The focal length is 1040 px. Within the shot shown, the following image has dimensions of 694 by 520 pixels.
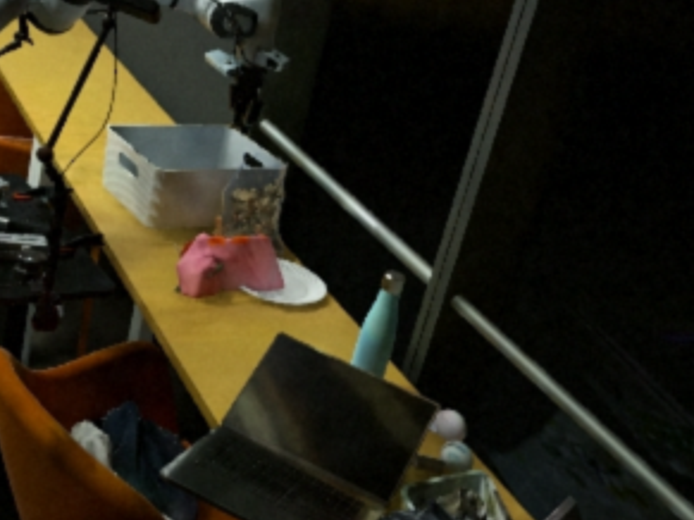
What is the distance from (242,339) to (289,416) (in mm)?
348

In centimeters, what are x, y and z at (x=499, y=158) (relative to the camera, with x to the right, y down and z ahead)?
(29.7, -19.7, 200.9)

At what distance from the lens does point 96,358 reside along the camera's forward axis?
2.116 meters

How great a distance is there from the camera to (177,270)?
7.308 feet

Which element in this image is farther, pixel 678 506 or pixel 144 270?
pixel 144 270

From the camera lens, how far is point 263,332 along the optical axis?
2.156 metres

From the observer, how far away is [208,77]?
10.253 feet

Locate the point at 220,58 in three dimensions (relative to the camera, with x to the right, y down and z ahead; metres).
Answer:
(-0.302, -0.481, 2.476)

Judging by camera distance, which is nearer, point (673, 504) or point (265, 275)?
point (673, 504)

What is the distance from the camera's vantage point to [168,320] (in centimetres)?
210.3

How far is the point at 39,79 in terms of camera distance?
3298mm

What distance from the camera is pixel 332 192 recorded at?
2554 millimetres

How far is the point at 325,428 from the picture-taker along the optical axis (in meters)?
1.780

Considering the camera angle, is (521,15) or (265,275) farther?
(265,275)

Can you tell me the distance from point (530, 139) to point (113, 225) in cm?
101.7

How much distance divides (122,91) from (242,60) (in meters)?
1.038

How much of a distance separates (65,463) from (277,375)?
0.412 metres
